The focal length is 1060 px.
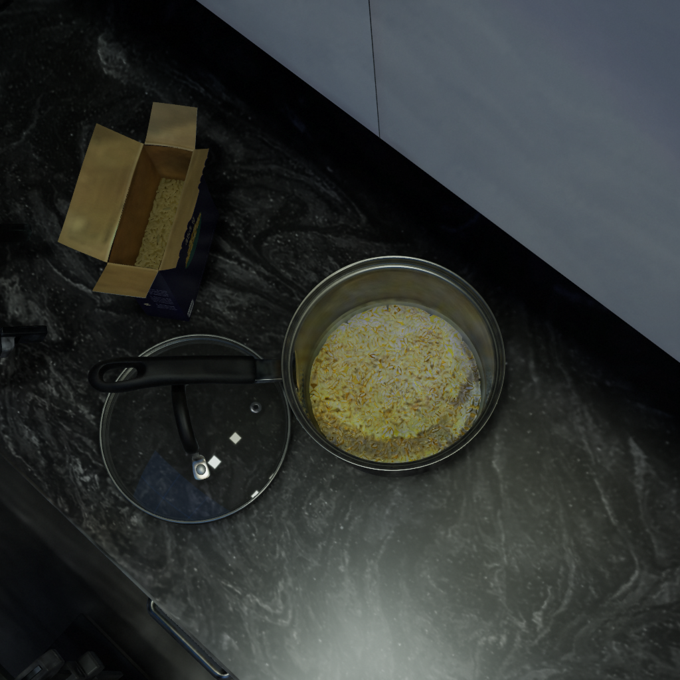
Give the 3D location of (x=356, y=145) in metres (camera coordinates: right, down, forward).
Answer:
(0.015, -0.184, 1.003)

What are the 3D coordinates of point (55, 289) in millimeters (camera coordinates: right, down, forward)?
(-263, -47, 982)

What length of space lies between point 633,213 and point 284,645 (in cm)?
59.5

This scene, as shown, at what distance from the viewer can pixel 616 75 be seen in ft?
1.04

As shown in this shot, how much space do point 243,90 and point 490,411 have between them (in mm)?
421

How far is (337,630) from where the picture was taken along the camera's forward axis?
0.87 metres

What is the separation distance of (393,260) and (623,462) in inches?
10.24

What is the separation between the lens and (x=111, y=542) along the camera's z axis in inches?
35.76

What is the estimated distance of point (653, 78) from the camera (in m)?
0.31

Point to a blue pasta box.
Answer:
(122, 175)

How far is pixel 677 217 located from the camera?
35.8 centimetres

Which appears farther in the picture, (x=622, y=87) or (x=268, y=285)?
(x=268, y=285)

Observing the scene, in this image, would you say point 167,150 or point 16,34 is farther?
point 16,34

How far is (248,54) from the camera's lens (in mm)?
1041

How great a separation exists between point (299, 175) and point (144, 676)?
3.216 ft

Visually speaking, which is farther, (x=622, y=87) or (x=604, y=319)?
(x=604, y=319)

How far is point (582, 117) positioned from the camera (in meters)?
0.35

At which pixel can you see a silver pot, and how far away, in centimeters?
(345,285), 87.6 centimeters

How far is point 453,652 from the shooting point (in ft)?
2.83
